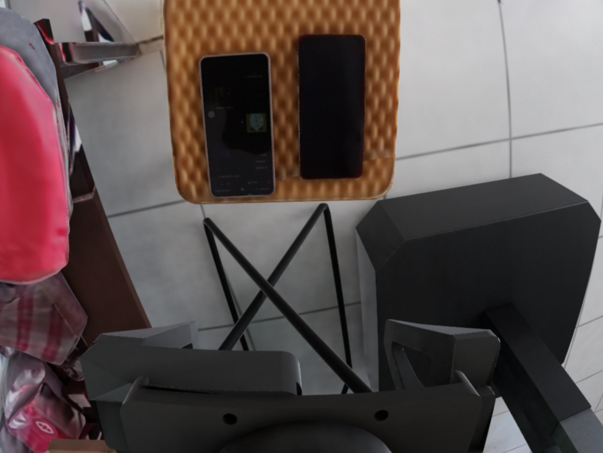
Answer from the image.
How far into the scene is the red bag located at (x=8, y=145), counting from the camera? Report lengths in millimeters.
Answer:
approximately 363mm
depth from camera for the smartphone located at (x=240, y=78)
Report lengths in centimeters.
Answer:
approximately 41.2cm
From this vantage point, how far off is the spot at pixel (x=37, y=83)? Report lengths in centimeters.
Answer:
approximately 36.0cm
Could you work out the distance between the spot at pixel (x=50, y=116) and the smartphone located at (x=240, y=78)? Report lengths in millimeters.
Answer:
approximately 222mm
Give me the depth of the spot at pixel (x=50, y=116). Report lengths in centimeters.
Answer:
approximately 37.6cm
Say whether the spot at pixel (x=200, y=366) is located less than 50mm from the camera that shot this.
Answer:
no
